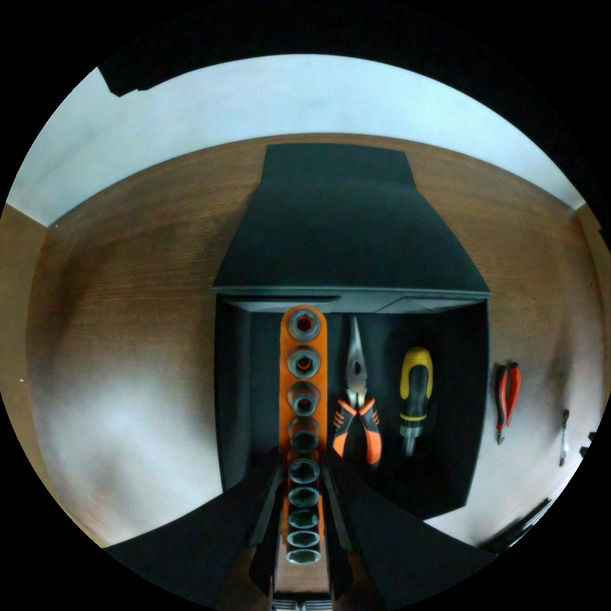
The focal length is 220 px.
(1) Tell me whether the red handled cutting pliers at (506, 413) is left or right of the end effector. Tell me briefly.
Solution: Right for the red handled cutting pliers at (506, 413).
(2) How far forward until the jaws are level with the red handled cutting pliers at (506, 413) (inches)? A rough figure will do. Tell me briefly.
Solution: About 3 inches.
